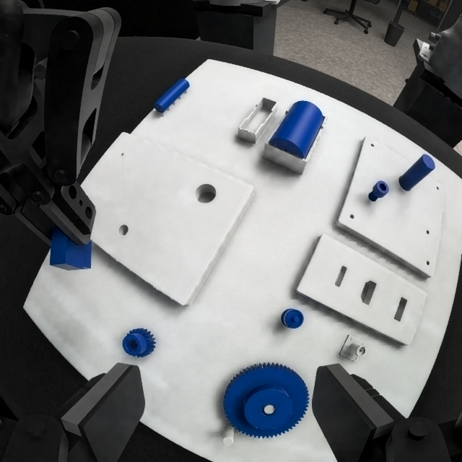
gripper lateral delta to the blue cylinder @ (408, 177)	right 16.5 centimetres
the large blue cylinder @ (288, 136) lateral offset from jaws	right 4.7 centimetres
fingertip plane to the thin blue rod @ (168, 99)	14.6 centimetres
